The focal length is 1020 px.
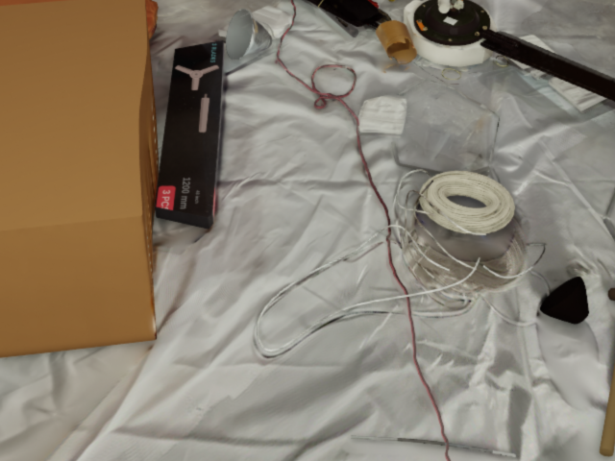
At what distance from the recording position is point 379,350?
1.922 meters

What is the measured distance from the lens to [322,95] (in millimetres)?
2390

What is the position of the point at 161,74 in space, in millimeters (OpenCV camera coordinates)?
(-352, -377, 2454)

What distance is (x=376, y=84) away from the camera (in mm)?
2432

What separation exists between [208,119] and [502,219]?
0.698 metres

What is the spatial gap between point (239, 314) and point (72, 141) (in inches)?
18.09

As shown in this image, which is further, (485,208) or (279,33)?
(279,33)

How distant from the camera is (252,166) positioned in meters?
2.242

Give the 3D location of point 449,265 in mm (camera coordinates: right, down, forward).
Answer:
(287, 71, 2060)

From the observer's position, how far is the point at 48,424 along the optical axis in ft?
5.958

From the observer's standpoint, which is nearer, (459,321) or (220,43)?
(459,321)

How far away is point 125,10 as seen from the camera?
6.841ft

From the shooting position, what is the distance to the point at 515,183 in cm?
221.6

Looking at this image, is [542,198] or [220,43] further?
[220,43]

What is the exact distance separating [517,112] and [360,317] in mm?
707

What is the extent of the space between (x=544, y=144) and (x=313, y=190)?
54.4 cm

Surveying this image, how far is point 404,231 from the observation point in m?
2.121
